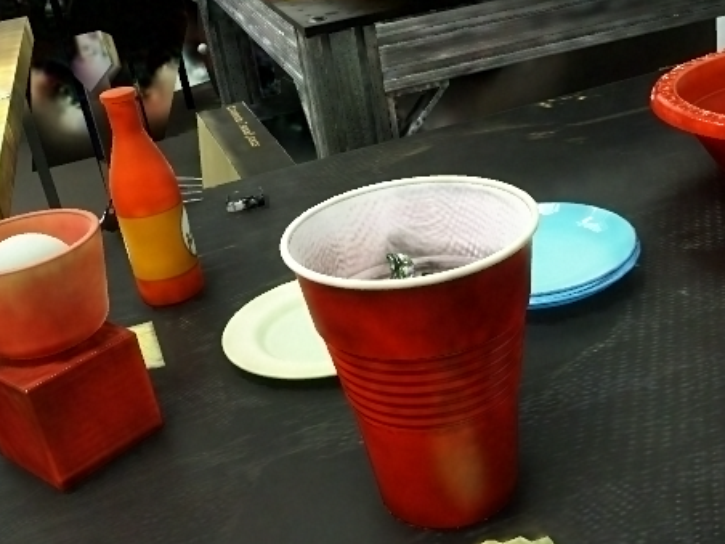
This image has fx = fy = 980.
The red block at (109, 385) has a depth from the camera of 376 mm.
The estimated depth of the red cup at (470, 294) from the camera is 267 mm.
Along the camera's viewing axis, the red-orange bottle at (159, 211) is 478 mm out.
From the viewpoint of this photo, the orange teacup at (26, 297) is 349 mm away.
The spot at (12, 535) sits 353 mm from the camera.
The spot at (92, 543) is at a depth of 342 mm.
